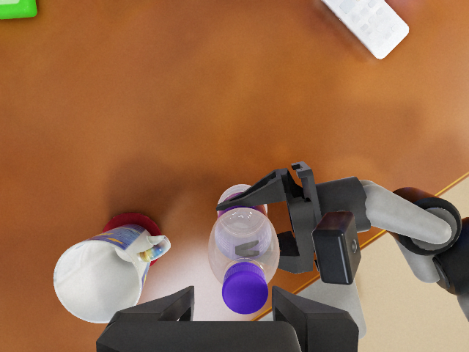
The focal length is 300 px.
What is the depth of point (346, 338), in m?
0.114
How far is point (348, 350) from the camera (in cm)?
11.4
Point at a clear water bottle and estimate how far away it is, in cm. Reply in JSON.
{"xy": [229, 238], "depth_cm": 22.8}
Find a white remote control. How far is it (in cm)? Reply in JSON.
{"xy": [384, 24], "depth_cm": 36.3}
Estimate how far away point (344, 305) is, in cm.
106.2
